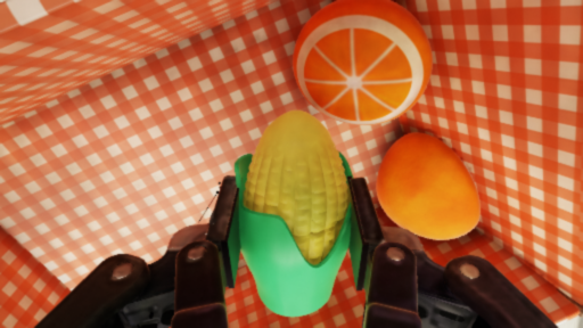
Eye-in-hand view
Input: Which object lies further away from the lens, the orange fruit located at x=449, y=197 or the halved orange located at x=335, y=60?
Output: The orange fruit, I'd say.
Input: How much distance separates the camera from the point at x=308, y=273 in meters?
Output: Depth: 0.125 m.
Input: I want to know how far the point at x=408, y=222 is from the camera. (Unit: meters)
Output: About 0.178 m from the camera.
